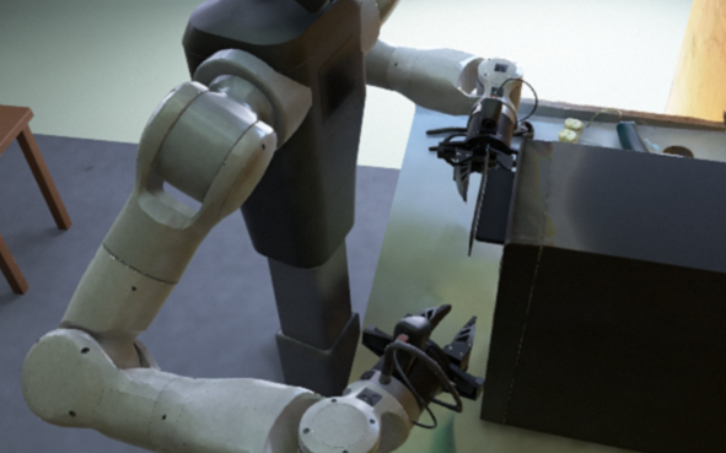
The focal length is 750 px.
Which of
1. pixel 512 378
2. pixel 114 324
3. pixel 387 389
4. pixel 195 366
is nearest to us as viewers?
pixel 387 389

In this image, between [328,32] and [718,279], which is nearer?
[718,279]

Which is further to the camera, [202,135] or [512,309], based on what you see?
[512,309]

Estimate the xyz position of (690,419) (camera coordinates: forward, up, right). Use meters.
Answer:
(0.938, -0.242, 0.412)

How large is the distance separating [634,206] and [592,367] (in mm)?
214

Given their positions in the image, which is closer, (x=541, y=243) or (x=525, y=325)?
(x=541, y=243)

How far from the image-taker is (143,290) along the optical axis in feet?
2.644

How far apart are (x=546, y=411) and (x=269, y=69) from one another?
0.577m

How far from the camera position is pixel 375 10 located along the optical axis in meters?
0.994

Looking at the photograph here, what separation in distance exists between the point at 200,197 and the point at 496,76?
605 mm

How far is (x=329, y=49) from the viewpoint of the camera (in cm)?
90.5

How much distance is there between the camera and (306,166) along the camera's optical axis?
95.8 cm

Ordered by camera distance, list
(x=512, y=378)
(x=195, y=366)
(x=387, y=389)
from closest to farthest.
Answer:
(x=387, y=389)
(x=512, y=378)
(x=195, y=366)

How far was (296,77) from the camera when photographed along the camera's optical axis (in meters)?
0.865

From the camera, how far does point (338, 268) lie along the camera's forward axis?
123.6cm

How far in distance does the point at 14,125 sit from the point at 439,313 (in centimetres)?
169.1

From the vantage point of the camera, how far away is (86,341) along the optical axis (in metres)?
0.796

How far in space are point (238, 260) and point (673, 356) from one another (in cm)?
166.7

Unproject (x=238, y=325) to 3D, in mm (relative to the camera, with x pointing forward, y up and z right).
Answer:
(2170, -287, -358)

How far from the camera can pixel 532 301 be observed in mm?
861

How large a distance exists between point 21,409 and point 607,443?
159.2 centimetres

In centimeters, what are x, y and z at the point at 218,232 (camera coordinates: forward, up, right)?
(244.7, -2.0, -47.1)

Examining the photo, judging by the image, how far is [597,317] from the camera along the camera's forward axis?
851 millimetres
